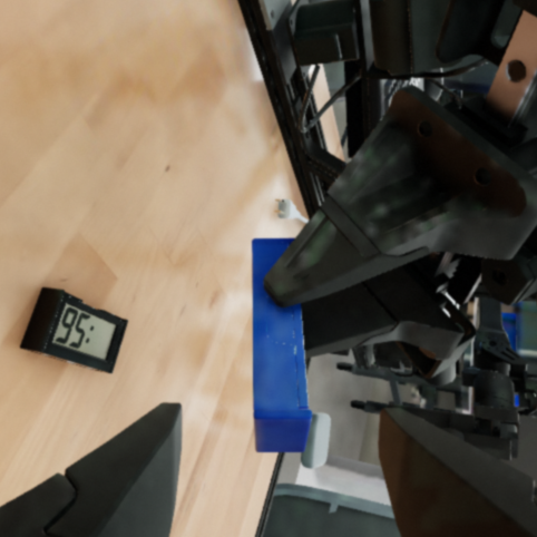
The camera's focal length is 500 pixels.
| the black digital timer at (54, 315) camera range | 26.0 centimetres. |
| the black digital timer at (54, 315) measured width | 3.2 centimetres. |
